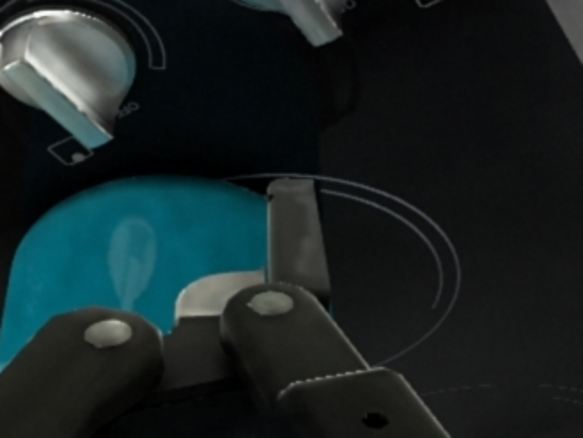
Input: What's the distance from my viewpoint to the point at [38, 15]? (Unit: cm) Number only.
Output: 29.5
Input: Between the stove knob @ [32, 64] and the point at [319, 64], how far is it? (Unit: cm) Number only.
Output: 8.4
Input: Depth reading at the point at [20, 75]? (Unit: cm) Number only.
Output: 29.1
Input: How far away from the viewer does the point at [101, 220] sit? (Unit: cm) Number only.
Output: 33.6
Input: distance camera the stove knob @ [32, 64]
(Unit: cm) Number only.
Output: 28.9
Input: Find the distance between the point at [82, 2] and the camera. (Unit: cm) Number only.
Output: 29.8
